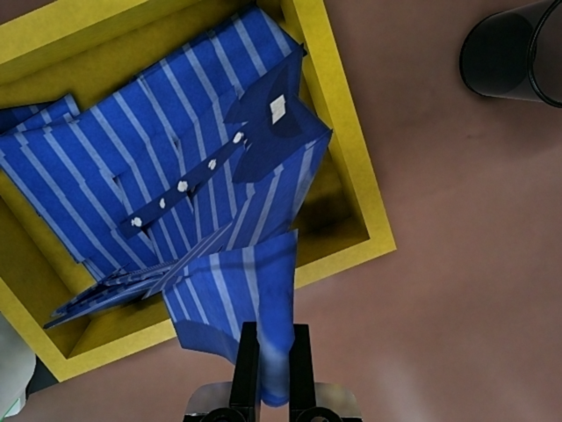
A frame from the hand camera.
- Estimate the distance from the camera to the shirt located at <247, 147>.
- Around 26.3 cm.
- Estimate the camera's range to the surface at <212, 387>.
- Around 10.1 cm.
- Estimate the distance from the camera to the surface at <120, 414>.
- Around 47.4 cm.
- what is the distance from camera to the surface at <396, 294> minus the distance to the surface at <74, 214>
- Around 9.8 cm.
